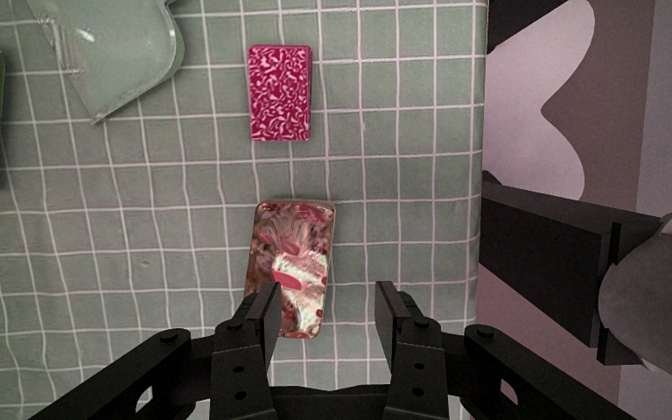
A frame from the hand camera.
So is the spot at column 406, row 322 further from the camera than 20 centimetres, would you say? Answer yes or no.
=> no
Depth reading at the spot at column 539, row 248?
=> 49.0 centimetres
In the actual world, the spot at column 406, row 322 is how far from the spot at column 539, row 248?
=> 47.1 centimetres
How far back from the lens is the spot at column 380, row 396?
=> 7.7 centimetres
